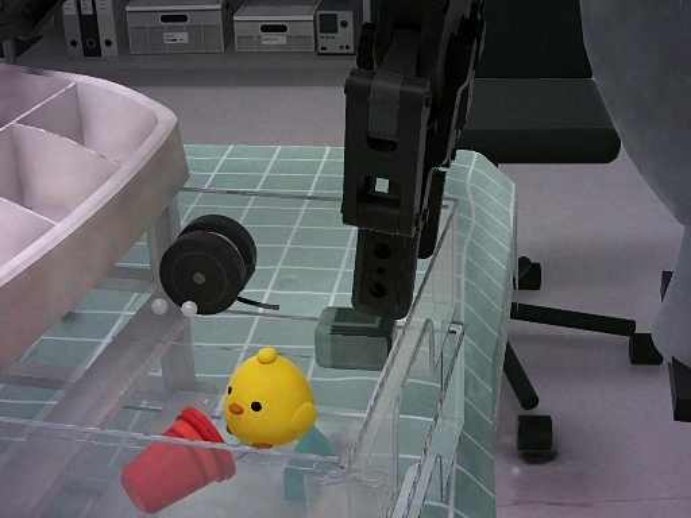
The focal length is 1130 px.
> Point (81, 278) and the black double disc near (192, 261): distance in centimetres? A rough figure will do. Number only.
9
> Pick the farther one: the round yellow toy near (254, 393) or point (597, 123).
point (597, 123)
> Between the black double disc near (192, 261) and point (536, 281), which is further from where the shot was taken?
point (536, 281)
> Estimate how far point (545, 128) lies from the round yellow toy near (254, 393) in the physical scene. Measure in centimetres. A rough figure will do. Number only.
152
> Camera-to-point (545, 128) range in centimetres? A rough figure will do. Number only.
186
